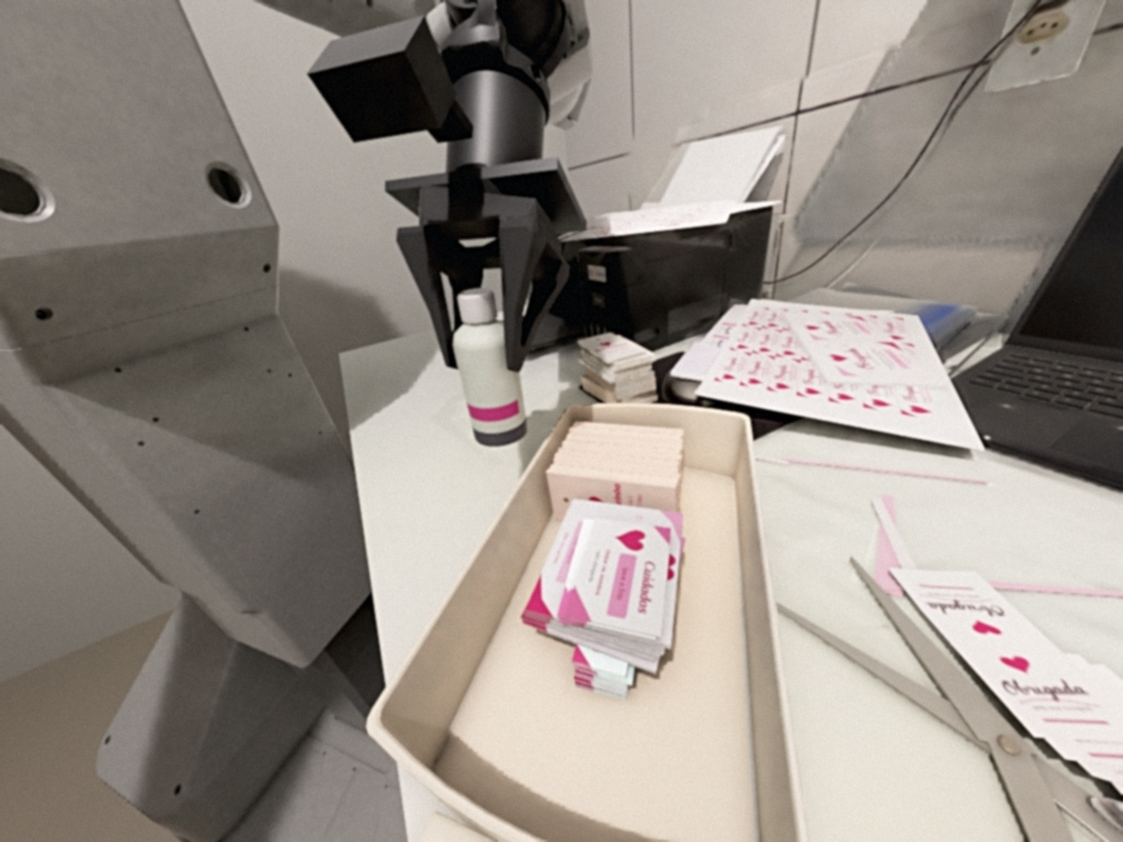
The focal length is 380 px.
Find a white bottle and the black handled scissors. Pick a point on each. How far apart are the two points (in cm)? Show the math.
White bottle: at (499, 386), depth ≈ 23.0 cm
Black handled scissors: at (1018, 759), depth ≈ 15.3 cm
Gap across the image ≈ 27.0 cm
Depth gap = 23.0 - 15.3 = 7.7 cm
Total distance = √(gap across the image² + depth gap²) = √(27.0² + 7.7²) = 28.1 cm
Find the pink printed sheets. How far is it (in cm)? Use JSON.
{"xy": [846, 351], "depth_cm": 42.9}
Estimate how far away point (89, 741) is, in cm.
91.3
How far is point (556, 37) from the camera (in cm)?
23.7
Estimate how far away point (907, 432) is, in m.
0.315
